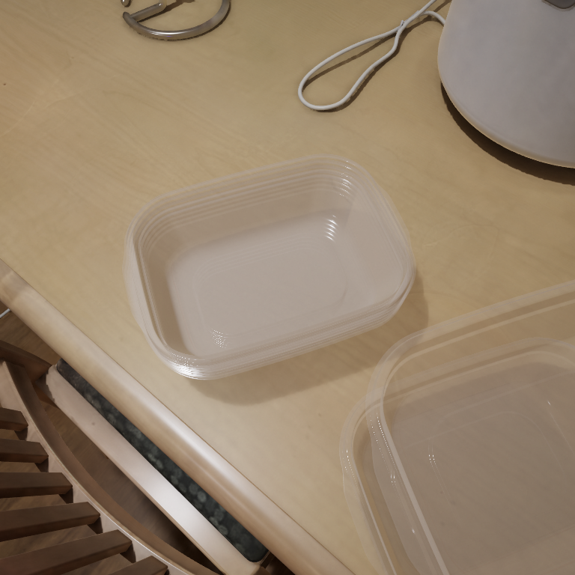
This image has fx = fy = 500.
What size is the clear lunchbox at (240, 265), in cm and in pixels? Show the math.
True size ≈ 20.9 cm
Edge pixels: (128, 298), (402, 219)
Size in pixels = √((402 − 128)² + (298 − 219)²) = 285 px
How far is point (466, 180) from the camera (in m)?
0.501
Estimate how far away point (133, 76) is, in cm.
56.6
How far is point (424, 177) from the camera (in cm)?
50.2
